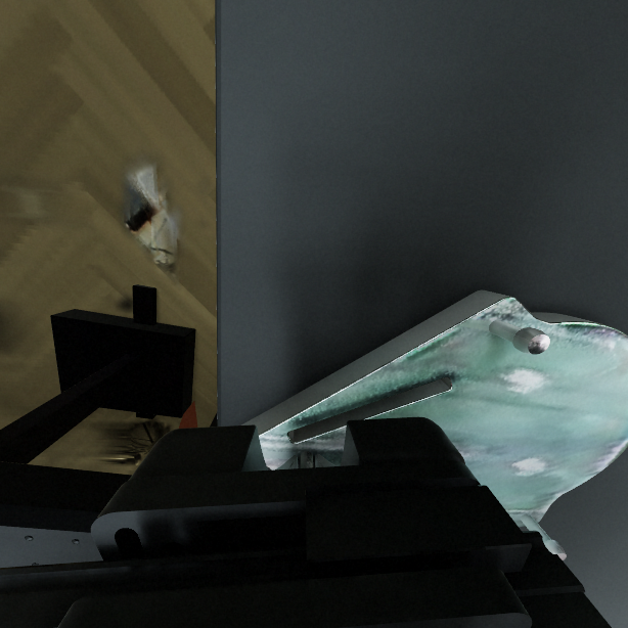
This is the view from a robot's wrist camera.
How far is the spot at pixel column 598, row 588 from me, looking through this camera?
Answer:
Approximately 236 mm
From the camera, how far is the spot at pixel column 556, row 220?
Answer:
Approximately 127 mm
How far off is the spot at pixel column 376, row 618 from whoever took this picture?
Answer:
Approximately 22 mm
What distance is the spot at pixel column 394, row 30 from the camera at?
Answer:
Approximately 101 mm
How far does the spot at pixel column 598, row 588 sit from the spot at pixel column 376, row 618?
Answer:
Approximately 449 mm
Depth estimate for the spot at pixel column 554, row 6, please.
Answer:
Approximately 101 mm
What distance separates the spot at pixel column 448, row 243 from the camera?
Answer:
Approximately 128 mm
